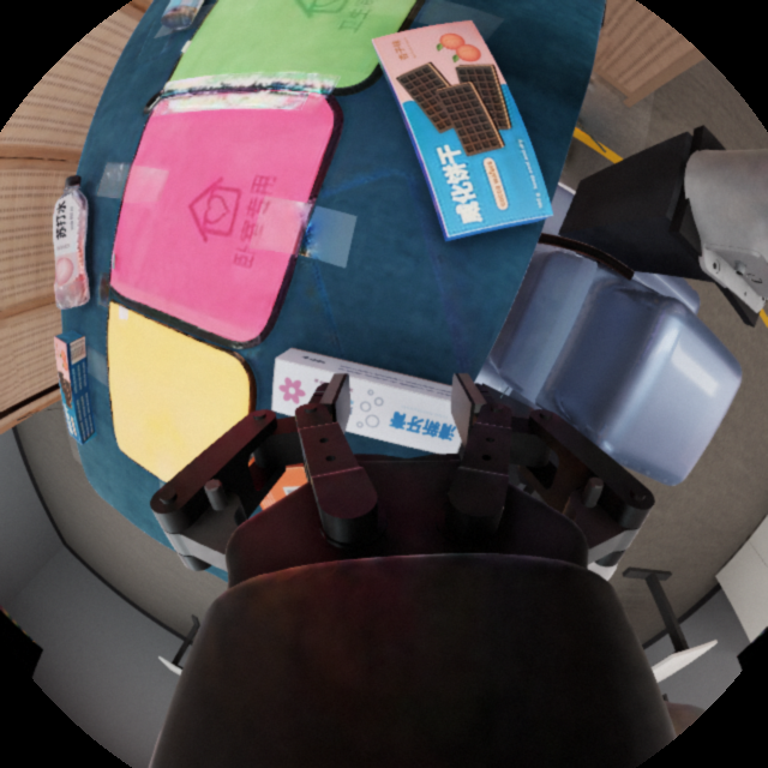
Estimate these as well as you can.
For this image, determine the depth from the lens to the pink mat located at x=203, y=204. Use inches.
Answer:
10.8
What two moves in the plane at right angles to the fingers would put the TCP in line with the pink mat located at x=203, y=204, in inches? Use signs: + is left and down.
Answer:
[+8.5, -5.7]
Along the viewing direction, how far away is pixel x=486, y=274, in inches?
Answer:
10.7
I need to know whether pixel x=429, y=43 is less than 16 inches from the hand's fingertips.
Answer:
yes
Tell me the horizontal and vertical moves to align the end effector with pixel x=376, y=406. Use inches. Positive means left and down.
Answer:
[+0.7, +2.6]
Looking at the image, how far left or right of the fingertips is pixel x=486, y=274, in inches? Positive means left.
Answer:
-3.3
